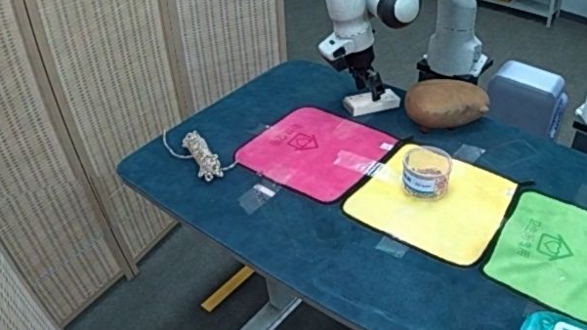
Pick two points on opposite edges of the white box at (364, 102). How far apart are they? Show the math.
True size ≈ 14.2 cm
Endpoints: (345, 107), (399, 96)
Size in pixels = √((399 − 345)² + (107 − 96)²) = 55 px
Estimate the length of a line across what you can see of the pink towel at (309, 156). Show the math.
True size ≈ 36.0 cm
Endpoints: (237, 165), (397, 146)
Size in pixels = √((397 − 237)² + (165 − 146)²) = 161 px
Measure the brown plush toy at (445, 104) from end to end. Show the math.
True size ≈ 20.8 cm
Endpoints: (405, 109), (489, 99)
Size in pixels = √((489 − 405)² + (109 − 99)²) = 85 px
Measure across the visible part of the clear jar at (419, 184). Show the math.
True size ≈ 9.0 cm
Endpoints: (402, 183), (447, 188)
Size in pixels = √((447 − 402)² + (188 − 183)²) = 45 px
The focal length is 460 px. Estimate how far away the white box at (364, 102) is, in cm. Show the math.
Depth = focal length × true size ÷ size in pixels = 460 × 14.2 ÷ 55 = 118.8 cm
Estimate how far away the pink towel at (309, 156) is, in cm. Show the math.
Depth = focal length × true size ÷ size in pixels = 460 × 36.0 ÷ 161 = 102.9 cm
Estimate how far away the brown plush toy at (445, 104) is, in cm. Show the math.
Depth = focal length × true size ÷ size in pixels = 460 × 20.8 ÷ 85 = 112.6 cm
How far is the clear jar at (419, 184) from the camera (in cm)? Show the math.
Depth = focal length × true size ÷ size in pixels = 460 × 9.0 ÷ 45 = 92.0 cm
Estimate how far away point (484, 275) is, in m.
0.76
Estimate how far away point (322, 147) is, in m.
1.05
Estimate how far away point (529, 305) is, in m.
0.71
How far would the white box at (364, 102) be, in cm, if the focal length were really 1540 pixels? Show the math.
Depth = focal length × true size ÷ size in pixels = 1540 × 14.2 ÷ 55 = 397.6 cm
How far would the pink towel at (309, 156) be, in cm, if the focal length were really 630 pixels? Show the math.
Depth = focal length × true size ÷ size in pixels = 630 × 36.0 ÷ 161 = 140.9 cm
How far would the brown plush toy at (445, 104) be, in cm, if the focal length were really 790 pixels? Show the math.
Depth = focal length × true size ÷ size in pixels = 790 × 20.8 ÷ 85 = 193.3 cm
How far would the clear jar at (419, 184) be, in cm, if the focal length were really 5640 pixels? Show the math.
Depth = focal length × true size ÷ size in pixels = 5640 × 9.0 ÷ 45 = 1128.0 cm
